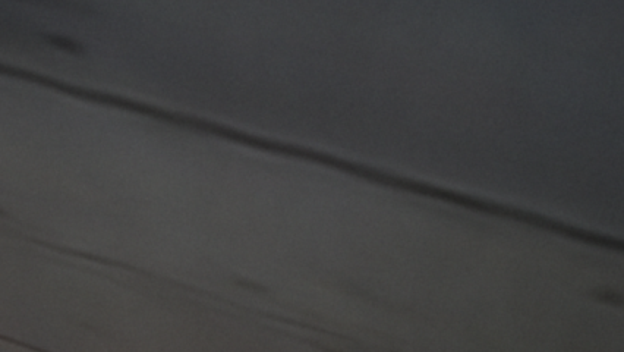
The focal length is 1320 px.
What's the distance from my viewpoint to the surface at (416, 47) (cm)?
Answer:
13.6 cm.
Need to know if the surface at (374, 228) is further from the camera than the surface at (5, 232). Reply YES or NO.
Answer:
NO.
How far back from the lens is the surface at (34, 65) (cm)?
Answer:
16.8 cm.
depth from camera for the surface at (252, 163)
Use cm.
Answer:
17.0 cm.
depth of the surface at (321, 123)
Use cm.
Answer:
15.5 cm.
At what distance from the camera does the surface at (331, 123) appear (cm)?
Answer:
15.5 cm.
